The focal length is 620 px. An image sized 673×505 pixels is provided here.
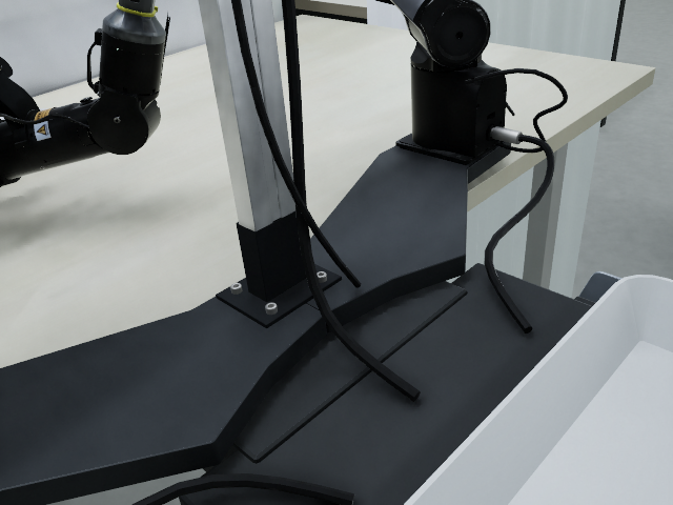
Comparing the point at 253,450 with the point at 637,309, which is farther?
the point at 637,309

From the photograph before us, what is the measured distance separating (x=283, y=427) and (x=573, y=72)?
0.773 meters

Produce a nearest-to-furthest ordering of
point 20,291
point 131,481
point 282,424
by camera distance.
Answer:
point 131,481, point 282,424, point 20,291

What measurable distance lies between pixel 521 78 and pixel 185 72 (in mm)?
571

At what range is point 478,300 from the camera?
18.66 inches

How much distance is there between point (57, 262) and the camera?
0.602m

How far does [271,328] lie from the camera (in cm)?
42.9

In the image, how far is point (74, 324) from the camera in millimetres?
518

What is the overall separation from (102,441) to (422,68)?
45.9 cm

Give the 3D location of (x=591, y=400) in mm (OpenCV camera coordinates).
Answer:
(154, 89, 376)

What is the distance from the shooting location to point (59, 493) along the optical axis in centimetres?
33.9

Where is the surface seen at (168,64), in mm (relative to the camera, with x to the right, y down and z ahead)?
(-309, -346, 1146)

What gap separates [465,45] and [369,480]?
0.413m

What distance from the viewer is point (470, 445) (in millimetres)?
307

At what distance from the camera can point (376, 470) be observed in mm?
348

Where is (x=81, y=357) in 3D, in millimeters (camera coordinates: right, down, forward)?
(-172, 70, 418)

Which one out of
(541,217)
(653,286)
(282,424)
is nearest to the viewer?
(282,424)

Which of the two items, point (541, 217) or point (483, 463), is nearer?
point (483, 463)

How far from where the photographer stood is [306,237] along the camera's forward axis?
1.352ft

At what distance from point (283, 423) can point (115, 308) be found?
226 mm

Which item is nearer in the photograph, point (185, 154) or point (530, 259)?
point (185, 154)

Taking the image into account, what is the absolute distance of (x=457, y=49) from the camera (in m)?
0.584

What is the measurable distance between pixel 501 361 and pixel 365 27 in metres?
0.988
